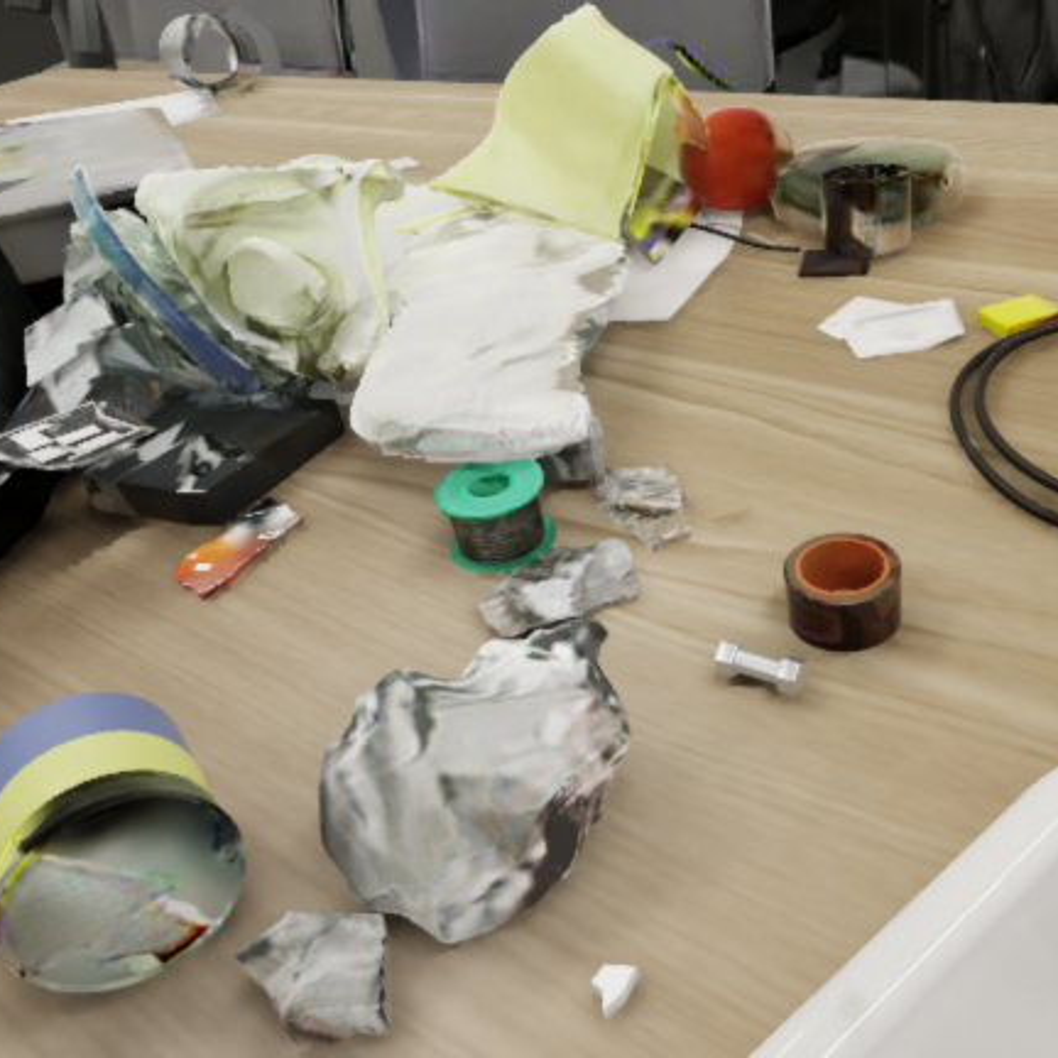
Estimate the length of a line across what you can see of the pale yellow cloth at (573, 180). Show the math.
Physical span ≈ 10.7 cm
Opposite edges: (494, 120), (629, 224)
Span in pixels = √((629 - 494)² + (224 - 120)²) = 170 px
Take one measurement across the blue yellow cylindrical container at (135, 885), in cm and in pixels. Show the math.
Physical span ≈ 8.9 cm
Opposite edges: (94, 693), (129, 984)
Span in pixels = √((129 - 94)² + (984 - 693)²) = 293 px
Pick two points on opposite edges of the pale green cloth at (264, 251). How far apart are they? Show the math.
Physical span ≈ 9.2 cm
Opposite edges: (255, 352), (272, 169)
Span in pixels = √((272 - 255)² + (352 - 169)²) = 184 px
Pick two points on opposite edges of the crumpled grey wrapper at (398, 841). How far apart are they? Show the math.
Physical span ≈ 13.2 cm
Opposite edges: (246, 974), (599, 669)
Span in pixels = √((599 - 246)² + (974 - 669)²) = 467 px
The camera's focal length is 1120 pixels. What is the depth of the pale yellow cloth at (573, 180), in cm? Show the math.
Distance from the camera = focal length × physical span / span in pixels = 1120 × 10.7 / 170 = 70.5 cm
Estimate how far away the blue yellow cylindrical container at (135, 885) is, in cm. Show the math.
Distance from the camera = focal length × physical span / span in pixels = 1120 × 8.9 / 293 = 34.0 cm
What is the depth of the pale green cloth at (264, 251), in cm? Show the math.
Distance from the camera = focal length × physical span / span in pixels = 1120 × 9.2 / 184 = 56.0 cm
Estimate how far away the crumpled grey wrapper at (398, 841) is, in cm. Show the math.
Distance from the camera = focal length × physical span / span in pixels = 1120 × 13.2 / 467 = 31.7 cm
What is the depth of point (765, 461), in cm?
53.3
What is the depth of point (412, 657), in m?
0.448
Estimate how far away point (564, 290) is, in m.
0.611
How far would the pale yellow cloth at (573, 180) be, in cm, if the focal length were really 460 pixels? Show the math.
Distance from the camera = focal length × physical span / span in pixels = 460 × 10.7 / 170 = 29.0 cm
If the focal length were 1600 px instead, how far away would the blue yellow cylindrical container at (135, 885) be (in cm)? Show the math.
Distance from the camera = focal length × physical span / span in pixels = 1600 × 8.9 / 293 = 48.6 cm
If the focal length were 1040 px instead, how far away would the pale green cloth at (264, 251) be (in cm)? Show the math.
Distance from the camera = focal length × physical span / span in pixels = 1040 × 9.2 / 184 = 52.0 cm
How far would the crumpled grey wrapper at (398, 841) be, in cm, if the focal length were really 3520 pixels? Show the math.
Distance from the camera = focal length × physical span / span in pixels = 3520 × 13.2 / 467 = 99.5 cm
